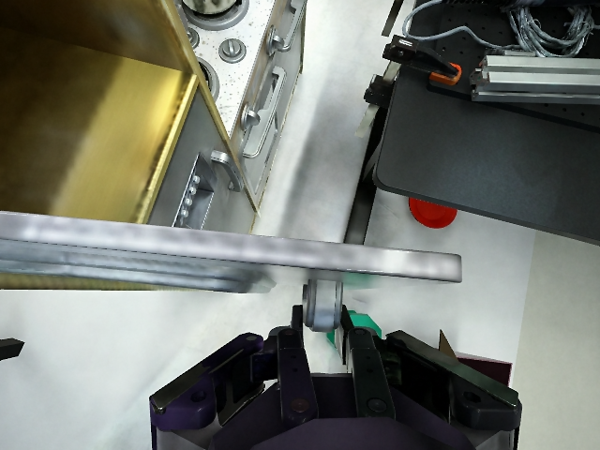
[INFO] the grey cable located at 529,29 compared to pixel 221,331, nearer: grey cable located at 529,29
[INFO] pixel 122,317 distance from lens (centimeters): 103.2
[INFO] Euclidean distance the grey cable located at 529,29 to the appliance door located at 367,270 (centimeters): 53.2
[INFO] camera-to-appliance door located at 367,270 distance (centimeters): 9.6
